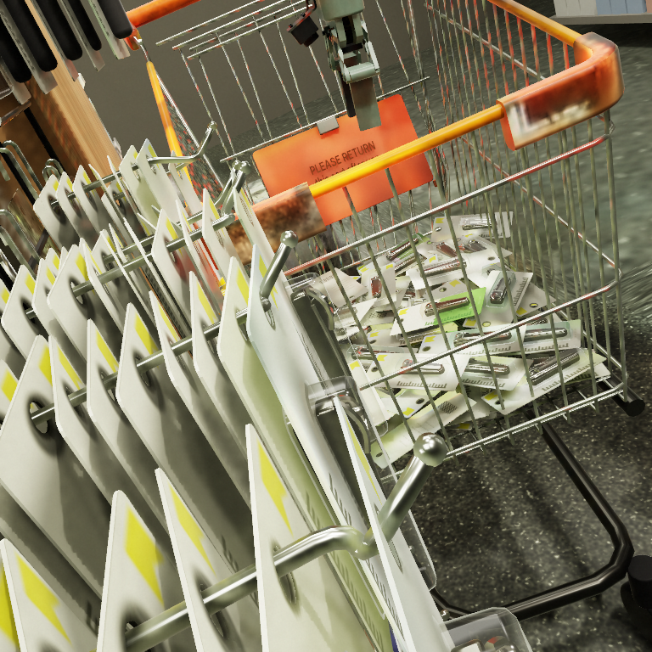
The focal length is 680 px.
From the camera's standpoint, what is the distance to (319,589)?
111 millimetres

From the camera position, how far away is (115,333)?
0.232 m

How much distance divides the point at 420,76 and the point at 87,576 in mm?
1090

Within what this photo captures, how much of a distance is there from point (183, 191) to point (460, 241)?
682 mm

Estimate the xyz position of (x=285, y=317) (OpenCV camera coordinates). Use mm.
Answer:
(-11, -2, 188)

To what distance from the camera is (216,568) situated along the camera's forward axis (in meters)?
0.110

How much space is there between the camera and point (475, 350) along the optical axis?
733mm

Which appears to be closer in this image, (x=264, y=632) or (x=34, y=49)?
(x=264, y=632)

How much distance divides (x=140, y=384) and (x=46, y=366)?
0.113 feet

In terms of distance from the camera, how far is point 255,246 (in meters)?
0.181

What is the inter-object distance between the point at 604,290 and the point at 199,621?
1.966ft

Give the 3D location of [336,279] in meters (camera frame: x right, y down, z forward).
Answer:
(0.009, -0.039, 0.565)

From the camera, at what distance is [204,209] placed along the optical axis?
0.697ft

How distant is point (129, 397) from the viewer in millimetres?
140

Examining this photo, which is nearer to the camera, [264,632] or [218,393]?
[264,632]

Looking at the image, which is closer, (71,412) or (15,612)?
(15,612)

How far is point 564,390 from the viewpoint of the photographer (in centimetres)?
67.2
